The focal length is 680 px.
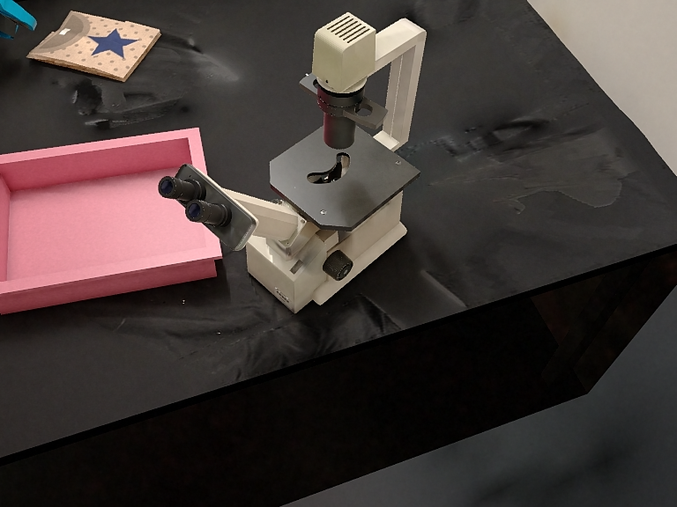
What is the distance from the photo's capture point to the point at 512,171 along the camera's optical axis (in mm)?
1336

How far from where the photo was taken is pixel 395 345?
192.2 cm

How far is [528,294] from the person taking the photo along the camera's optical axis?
1187 mm

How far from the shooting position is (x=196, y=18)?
1.577 meters

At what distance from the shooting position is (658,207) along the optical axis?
4.244ft

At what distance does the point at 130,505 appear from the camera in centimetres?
163.7

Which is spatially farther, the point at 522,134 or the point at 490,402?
the point at 490,402

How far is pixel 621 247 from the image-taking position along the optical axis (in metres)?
1.235

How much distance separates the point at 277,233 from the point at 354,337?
0.234 metres

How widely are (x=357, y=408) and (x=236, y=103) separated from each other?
86.6cm

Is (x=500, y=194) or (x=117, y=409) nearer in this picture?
(x=117, y=409)

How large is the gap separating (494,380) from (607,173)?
0.741 meters

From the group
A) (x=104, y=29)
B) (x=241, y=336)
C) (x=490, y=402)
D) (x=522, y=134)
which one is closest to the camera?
(x=241, y=336)

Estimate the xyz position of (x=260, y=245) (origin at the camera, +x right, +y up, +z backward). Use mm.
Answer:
(-124, 13, -1078)

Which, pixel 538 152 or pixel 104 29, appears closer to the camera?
pixel 538 152

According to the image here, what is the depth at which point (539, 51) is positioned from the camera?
5.106 ft

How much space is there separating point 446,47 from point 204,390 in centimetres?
96.8

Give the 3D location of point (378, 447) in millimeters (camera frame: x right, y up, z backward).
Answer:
(103, -500, -1747)

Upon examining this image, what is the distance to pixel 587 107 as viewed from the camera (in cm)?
144.9

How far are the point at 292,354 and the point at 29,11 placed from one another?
3.536ft

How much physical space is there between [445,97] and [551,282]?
0.491m

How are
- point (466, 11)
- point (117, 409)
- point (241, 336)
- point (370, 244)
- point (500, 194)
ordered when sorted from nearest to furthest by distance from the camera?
point (117, 409) < point (241, 336) < point (370, 244) < point (500, 194) < point (466, 11)

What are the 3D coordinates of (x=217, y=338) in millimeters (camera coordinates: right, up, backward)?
(-195, -137, -1092)
